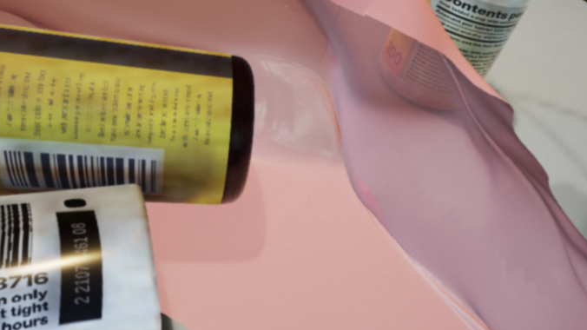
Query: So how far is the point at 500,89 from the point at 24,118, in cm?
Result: approx. 24 centimetres
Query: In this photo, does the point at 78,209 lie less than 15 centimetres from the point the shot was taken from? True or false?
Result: true
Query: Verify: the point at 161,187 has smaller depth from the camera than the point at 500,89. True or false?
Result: true
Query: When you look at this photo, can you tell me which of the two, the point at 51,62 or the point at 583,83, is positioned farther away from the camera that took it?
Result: the point at 583,83
